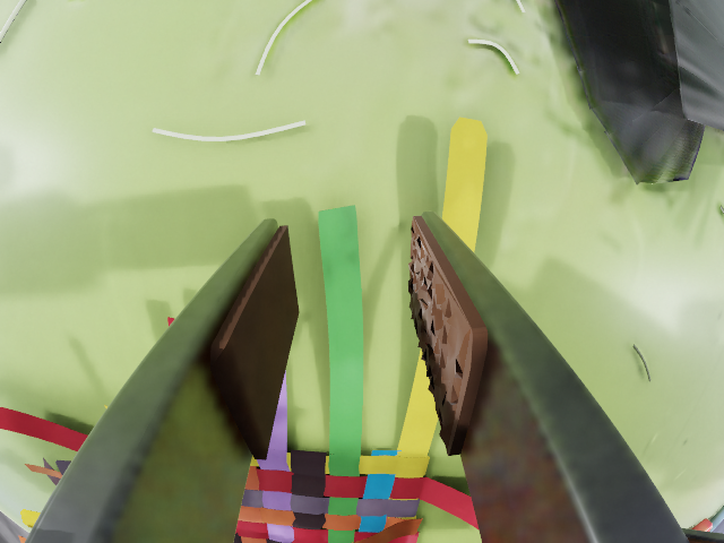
Is the pointing axis of your fingers within 0.03 m of the spot at <188, 170>?
No.
Relative to the hand, does the spot at <417, 205> fall on the left or right?
right
pointing at the spot at <367, 269>: required horizontal and vertical move
I need it in meters. No need to be exact. Leave out the unit. Use signs: + is right and down.
0.01, 0.02
How far away along the pointing direction is the spot at <367, 269> from the gripper fingertips (meters)? No need to be exact. Leave out the unit.
0.04
What's the approach distance from the fingertips to the spot at <417, 205> (meters)? No need to be exact. Leave out the unit.
0.04
What's the distance to the spot at <188, 170> from the camera position (meters)? No need to be exact. Leave out the unit.
0.12
